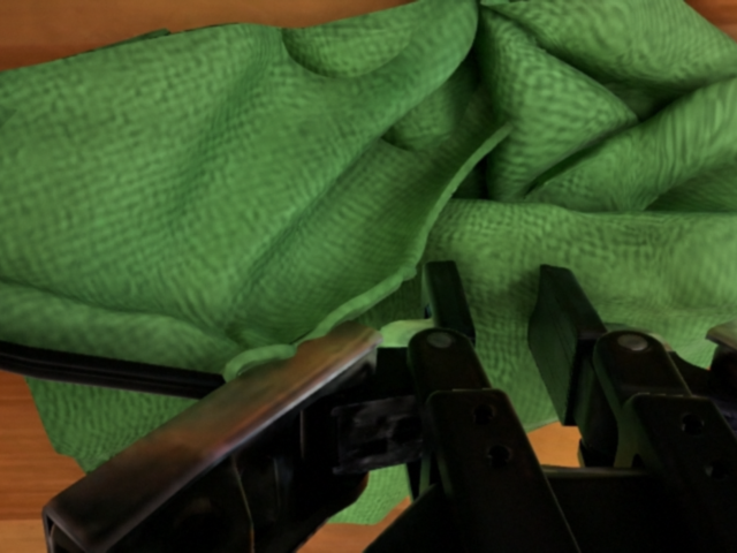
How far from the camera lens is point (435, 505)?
8.9 cm

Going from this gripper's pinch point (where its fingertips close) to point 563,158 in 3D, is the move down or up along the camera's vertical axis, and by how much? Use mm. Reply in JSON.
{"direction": "up", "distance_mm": 36}

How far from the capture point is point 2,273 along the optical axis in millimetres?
114

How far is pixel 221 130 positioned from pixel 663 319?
0.363ft

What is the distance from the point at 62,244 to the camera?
0.388 ft

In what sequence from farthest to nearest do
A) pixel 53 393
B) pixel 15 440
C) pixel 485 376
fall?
1. pixel 15 440
2. pixel 53 393
3. pixel 485 376

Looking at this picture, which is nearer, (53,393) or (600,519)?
(600,519)

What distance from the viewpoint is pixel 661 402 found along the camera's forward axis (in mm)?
101

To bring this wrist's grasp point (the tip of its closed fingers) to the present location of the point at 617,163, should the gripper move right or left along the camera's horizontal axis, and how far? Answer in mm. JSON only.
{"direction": "right", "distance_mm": 31}

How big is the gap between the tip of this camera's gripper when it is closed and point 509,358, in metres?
0.020

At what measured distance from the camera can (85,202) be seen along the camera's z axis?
0.121 metres

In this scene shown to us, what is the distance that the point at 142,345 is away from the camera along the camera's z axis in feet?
0.372

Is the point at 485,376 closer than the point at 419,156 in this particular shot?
Yes

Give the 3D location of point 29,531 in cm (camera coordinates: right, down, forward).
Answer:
(-11.4, 8.6, 24.0)

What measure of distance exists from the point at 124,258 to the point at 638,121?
0.128 meters

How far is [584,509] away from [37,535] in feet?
0.701

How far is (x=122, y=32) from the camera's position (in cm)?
17.4

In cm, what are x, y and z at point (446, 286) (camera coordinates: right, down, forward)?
(1.7, 0.2, 15.2)

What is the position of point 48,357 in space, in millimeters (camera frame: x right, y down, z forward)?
(-43, 11, 95)

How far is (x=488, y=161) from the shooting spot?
16.8 centimetres

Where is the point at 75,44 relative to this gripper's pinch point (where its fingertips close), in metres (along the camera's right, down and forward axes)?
(-0.102, -0.063, 0.005)

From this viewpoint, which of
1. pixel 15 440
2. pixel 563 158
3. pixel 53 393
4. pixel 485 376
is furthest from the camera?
pixel 15 440

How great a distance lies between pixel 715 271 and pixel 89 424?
5.48 inches

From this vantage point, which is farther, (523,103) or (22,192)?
(523,103)

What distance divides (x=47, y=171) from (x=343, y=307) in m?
0.055

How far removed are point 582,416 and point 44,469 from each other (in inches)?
6.98

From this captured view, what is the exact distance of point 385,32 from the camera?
148mm
